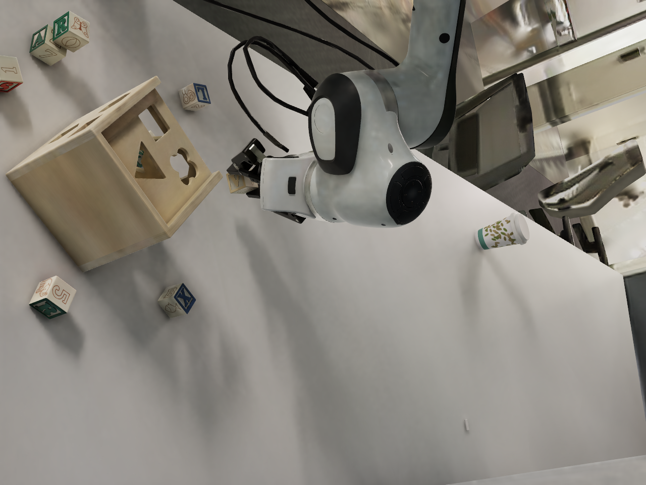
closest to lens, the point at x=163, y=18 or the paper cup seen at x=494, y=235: point at x=163, y=18
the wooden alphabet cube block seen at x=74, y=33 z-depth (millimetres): 901
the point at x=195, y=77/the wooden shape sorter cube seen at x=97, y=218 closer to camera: wooden shape sorter cube seen at x=97, y=218
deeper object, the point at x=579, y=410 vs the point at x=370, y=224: point at x=579, y=410
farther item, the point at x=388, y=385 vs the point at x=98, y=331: point at x=388, y=385
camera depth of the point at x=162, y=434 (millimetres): 919
